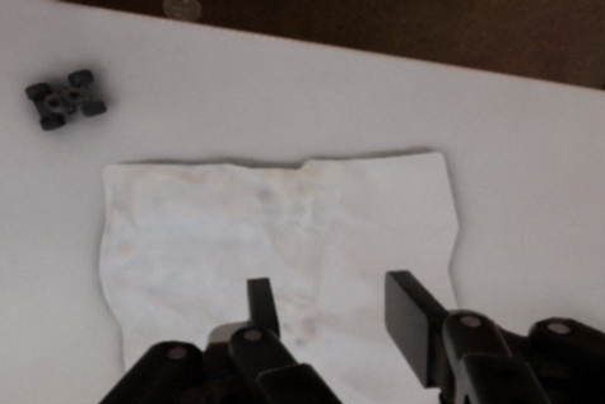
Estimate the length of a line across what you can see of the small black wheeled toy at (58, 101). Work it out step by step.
Physical size ~ 3.2 cm
Endpoints: (37, 109), (94, 90)
Size in pixels = sqrt((94 - 37)**2 + (109 - 90)**2) = 60 px
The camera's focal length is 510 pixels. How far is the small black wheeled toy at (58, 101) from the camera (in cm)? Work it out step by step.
Distance from the camera = focal length * physical size / size in pixels = 510 * 3.2 / 60 = 27.2 cm
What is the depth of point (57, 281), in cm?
31.0
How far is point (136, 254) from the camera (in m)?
0.296
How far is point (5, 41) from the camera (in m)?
0.280
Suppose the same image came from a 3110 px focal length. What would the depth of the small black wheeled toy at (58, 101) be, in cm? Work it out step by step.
Distance from the camera = focal length * physical size / size in pixels = 3110 * 3.2 / 60 = 165.9 cm
